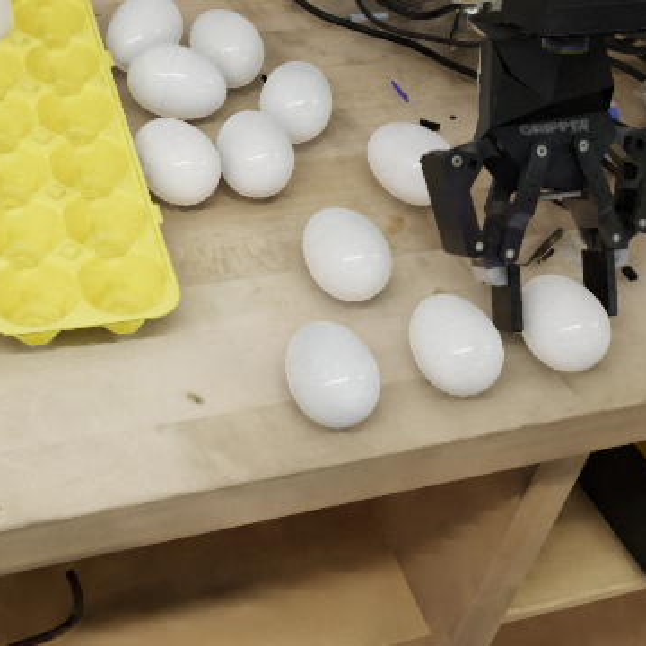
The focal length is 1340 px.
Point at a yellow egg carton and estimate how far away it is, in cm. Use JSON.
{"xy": [29, 207], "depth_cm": 73.8}
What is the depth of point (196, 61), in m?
0.826
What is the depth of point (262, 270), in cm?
76.8
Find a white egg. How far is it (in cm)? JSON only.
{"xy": [575, 322], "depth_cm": 71.4}
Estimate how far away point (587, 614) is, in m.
1.596
